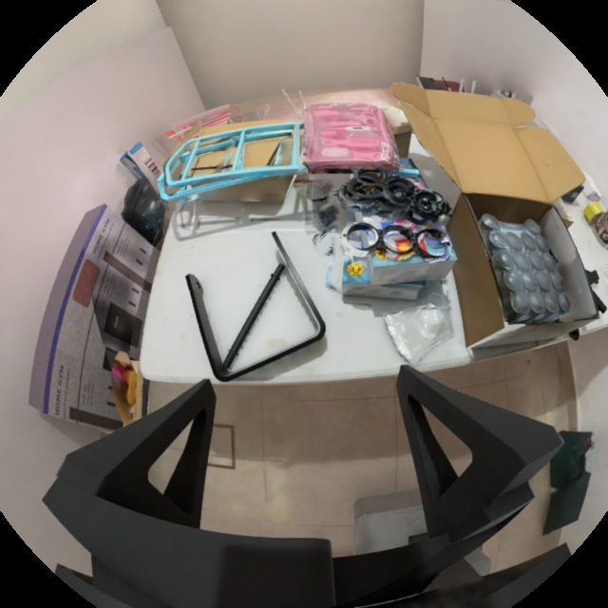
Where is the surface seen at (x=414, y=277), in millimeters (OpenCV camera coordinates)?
(183, -43, 391)

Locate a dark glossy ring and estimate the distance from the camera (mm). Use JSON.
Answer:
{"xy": [350, 186], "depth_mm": 389}

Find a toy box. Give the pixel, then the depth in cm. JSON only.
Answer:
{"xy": [353, 285], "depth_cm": 42.8}

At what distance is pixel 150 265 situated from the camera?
1.319 meters

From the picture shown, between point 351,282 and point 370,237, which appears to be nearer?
point 370,237

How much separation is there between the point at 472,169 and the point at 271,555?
0.585 m

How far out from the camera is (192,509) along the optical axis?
0.070m

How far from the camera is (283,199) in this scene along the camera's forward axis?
1.872 feet

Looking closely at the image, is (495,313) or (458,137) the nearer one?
(495,313)

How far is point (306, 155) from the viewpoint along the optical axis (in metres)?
0.420

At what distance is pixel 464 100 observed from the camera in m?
0.397

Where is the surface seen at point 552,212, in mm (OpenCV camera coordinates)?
(543, -201, 336)

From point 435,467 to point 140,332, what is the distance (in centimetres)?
146.8

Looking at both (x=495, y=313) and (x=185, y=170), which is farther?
(x=185, y=170)

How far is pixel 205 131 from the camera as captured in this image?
2.059ft

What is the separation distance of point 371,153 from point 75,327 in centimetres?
130.9

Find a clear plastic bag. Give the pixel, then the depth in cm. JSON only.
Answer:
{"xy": [418, 333], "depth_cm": 40.1}

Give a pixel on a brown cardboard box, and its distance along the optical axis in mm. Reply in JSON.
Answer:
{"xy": [506, 188], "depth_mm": 362}

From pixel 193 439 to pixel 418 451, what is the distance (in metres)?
0.095

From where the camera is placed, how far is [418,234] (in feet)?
1.172

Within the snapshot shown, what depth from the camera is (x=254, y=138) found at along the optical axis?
21.10 inches
